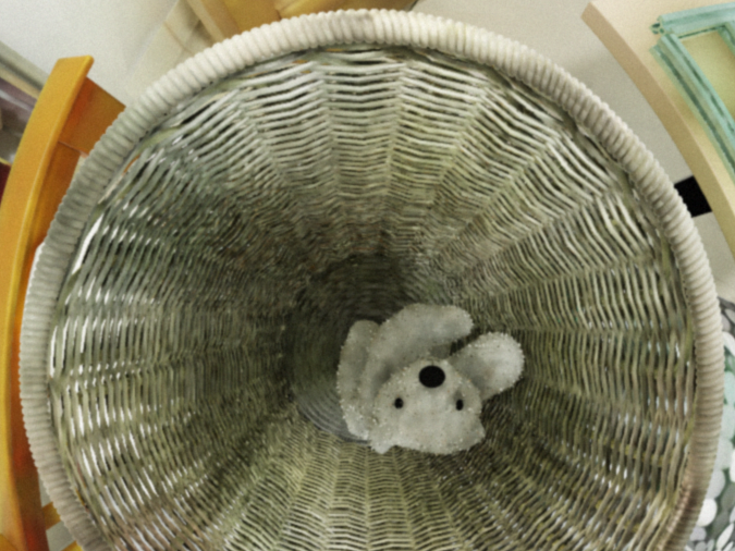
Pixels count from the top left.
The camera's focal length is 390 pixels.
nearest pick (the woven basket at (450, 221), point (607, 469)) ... Point (607, 469).
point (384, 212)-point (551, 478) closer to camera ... Point (551, 478).
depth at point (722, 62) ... 15.0 inches.
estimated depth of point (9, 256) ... 11.2 inches.
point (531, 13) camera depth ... 48.4 inches.
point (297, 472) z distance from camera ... 11.4 inches.
